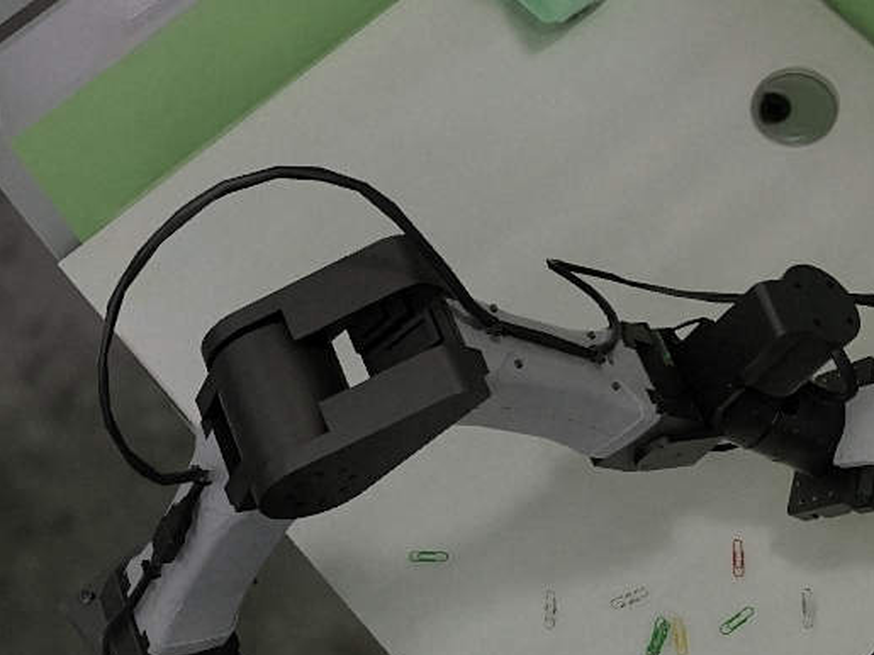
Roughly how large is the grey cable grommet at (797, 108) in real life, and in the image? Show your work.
Physical size ≈ 6.4 cm
Edges: (751, 108), (836, 108)
Size in the image = 836 - 751 = 85 px
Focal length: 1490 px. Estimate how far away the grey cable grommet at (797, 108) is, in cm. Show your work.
Distance from the camera = focal length × physical size / size in the image = 1490 × 6.4 / 85 = 112.2 cm
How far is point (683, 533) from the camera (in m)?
1.053
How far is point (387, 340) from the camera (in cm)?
73.7
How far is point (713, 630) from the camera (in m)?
1.029
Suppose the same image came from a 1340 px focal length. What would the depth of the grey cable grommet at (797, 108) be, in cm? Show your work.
Distance from the camera = focal length × physical size / size in the image = 1340 × 6.4 / 85 = 100.9 cm
